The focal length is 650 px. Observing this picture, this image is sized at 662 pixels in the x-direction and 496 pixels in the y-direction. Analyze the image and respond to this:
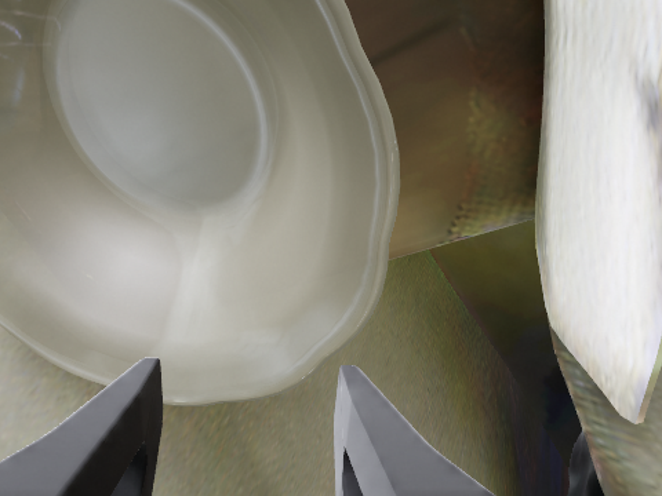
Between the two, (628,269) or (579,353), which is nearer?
(628,269)

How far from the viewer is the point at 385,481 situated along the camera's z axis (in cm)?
7.4

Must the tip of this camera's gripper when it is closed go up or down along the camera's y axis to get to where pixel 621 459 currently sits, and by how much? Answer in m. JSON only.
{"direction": "down", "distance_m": 0.032}

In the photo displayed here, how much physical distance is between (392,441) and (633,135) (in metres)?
0.097

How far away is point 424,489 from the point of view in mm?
70

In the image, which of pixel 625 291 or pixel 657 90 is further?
pixel 625 291

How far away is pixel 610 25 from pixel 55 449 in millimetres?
141

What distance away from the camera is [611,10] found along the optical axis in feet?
0.482

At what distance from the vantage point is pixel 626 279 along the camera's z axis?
15.2cm

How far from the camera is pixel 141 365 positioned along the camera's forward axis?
0.104 metres

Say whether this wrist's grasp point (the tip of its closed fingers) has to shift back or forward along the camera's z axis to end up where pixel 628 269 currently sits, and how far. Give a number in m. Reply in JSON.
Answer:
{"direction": "forward", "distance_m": 0.036}

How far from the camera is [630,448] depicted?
0.182 m

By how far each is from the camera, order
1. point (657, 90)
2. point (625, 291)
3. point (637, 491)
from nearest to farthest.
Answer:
point (657, 90) → point (625, 291) → point (637, 491)

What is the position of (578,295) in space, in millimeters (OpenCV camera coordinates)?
(66, 13, 177)

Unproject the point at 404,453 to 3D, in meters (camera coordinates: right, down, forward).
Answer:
(0.009, 0.025, 0.078)

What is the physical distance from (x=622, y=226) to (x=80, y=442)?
12.7 centimetres

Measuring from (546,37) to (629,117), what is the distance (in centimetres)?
5.8

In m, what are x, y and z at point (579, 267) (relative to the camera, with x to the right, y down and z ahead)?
(0.066, 0.005, 0.175)

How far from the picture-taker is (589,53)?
158 mm

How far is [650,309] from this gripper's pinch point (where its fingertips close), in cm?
8.9

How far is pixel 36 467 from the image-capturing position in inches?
2.69

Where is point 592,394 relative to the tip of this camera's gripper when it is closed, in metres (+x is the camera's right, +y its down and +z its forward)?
(0.091, 0.018, 0.077)

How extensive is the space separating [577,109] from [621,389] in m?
0.070

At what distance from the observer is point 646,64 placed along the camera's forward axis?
5.34 inches

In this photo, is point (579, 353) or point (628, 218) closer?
point (628, 218)

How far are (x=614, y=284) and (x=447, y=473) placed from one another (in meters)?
0.102

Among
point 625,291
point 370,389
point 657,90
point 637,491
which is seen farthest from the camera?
point 637,491
